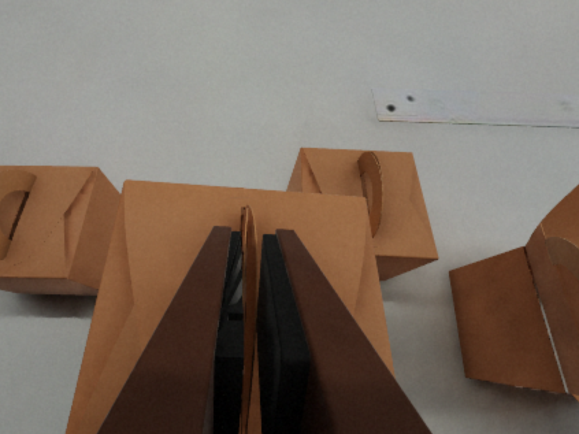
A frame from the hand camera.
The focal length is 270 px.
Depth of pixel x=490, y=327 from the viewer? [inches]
Somewhere near 10.3 inches.
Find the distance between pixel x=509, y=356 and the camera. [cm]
Pixel x=509, y=356 sits about 24.3 centimeters away.
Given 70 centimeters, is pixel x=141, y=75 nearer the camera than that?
Yes.
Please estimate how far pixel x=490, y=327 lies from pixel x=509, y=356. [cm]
Looks like 2.3 centimeters.
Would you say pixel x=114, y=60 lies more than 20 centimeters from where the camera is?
Yes.
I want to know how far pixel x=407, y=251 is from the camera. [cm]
Somewhere near 22.1 centimeters.
